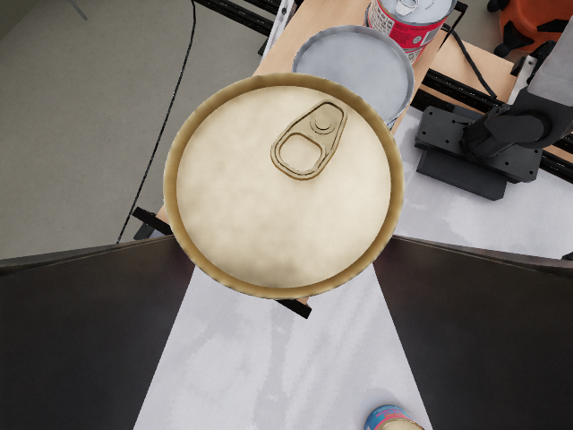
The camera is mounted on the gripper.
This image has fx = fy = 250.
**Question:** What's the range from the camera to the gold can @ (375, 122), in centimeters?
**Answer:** 9.5 cm

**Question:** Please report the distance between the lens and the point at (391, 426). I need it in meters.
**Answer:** 0.334 m

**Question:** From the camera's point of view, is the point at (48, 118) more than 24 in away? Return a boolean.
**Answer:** True

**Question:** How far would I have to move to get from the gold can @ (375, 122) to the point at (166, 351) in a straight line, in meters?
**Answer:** 0.443 m

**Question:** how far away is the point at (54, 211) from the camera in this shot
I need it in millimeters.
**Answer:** 1285 mm

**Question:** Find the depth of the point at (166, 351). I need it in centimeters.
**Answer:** 39.2 cm

